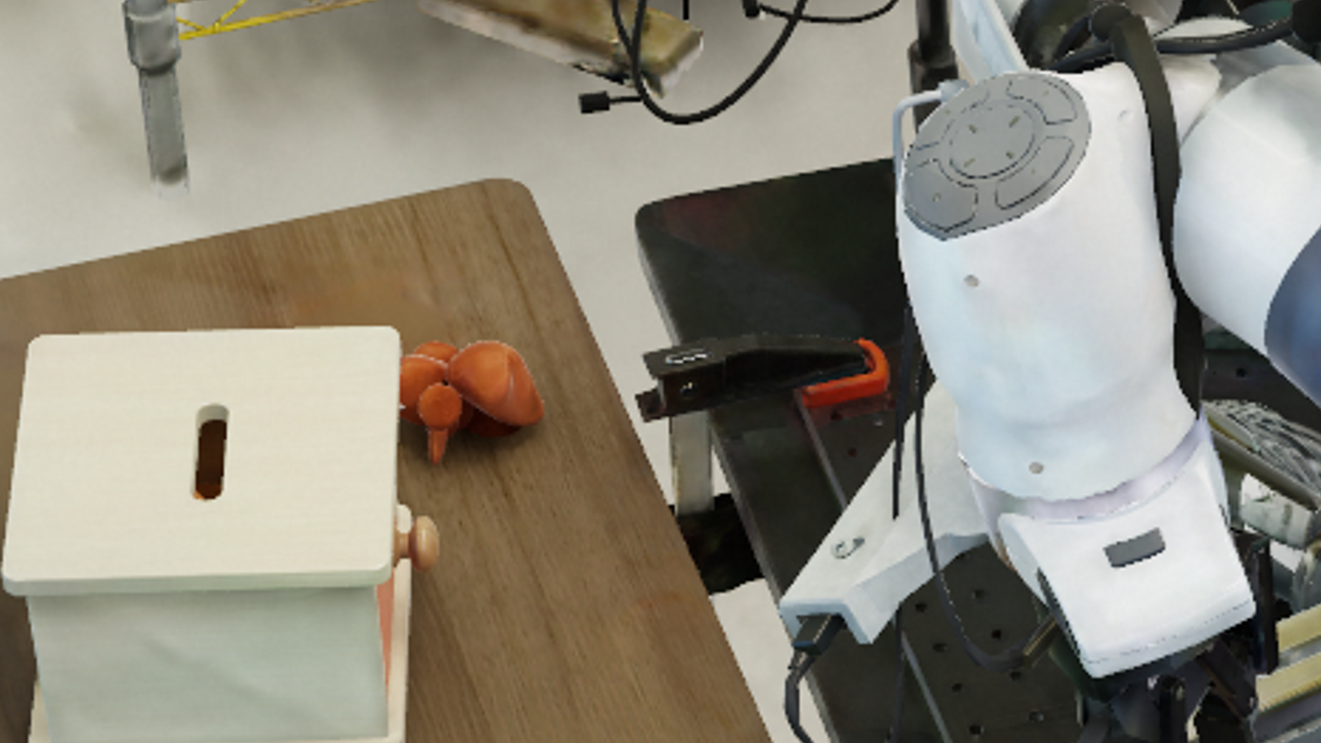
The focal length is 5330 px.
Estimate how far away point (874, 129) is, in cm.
362.8
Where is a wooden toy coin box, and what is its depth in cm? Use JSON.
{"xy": [216, 673], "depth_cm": 213.0}
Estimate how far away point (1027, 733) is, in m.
2.156
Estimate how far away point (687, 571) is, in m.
2.252
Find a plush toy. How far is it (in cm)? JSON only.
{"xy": [494, 387], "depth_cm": 227.1}
